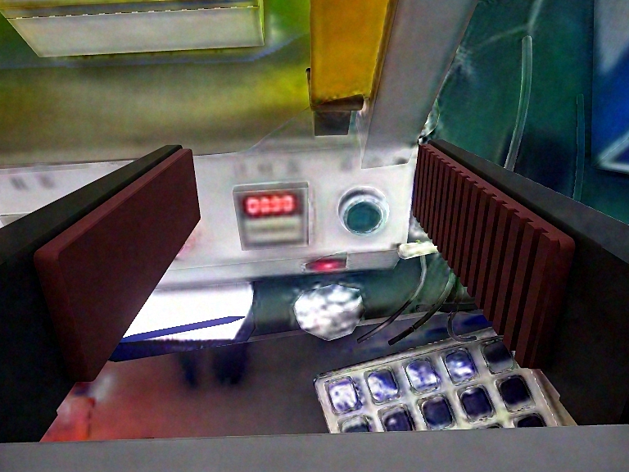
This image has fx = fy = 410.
Looking through the camera, the bent hose at [526, 65] is about 0.41 m away.
Between point [228, 132] and the crumpled ball at [332, 301], the one that lies farther from the camera is the crumpled ball at [332, 301].
The estimated depth of point [495, 386] from the camera is 0.66 m.
Seen from the camera, point [126, 328] lies at a depth of 0.07 m.
The actual distance between the bent hose at [526, 65] and the crumpled ball at [332, 301] is close to 0.30 m.
The photo places point [398, 392] at a depth of 0.67 m.
Along the camera's viewing axis, point [143, 130] is 0.26 m out.
Point [283, 256] has a depth from the camera of 0.32 m.
